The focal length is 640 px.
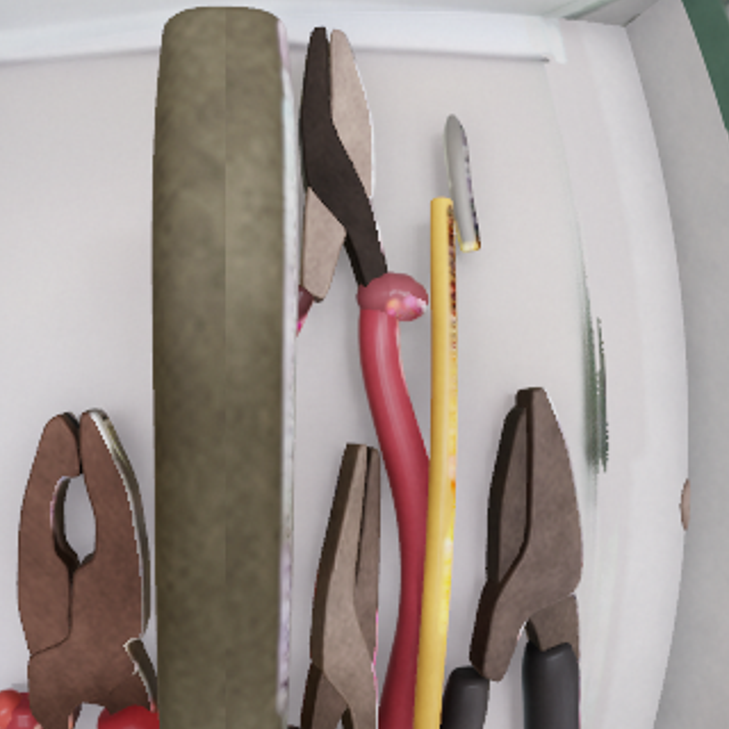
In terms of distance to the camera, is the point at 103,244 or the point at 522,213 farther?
the point at 522,213

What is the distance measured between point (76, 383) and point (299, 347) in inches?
2.23

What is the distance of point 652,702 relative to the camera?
18.2 centimetres

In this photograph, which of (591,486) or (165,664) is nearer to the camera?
(165,664)

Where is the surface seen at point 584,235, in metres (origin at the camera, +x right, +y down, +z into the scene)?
(0.066, -0.036, 0.181)

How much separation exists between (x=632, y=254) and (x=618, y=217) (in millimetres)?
12

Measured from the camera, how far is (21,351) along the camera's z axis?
144 millimetres

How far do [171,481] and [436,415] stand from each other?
8.5 cm

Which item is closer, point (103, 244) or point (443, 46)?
point (103, 244)

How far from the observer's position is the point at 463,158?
161 mm

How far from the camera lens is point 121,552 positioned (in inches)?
5.07

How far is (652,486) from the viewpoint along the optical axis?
182 millimetres

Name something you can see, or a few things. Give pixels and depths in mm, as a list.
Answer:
- black handled pliers [531, 511]: 154 mm
- red handled pliers [108, 595]: 128 mm

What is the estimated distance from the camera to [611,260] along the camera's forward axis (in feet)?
0.598

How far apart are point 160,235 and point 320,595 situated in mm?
102

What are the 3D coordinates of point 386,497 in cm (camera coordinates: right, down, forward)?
(0.6, 3.4, 16.3)

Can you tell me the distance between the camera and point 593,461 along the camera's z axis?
17.8 cm

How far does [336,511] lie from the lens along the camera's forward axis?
0.493 feet
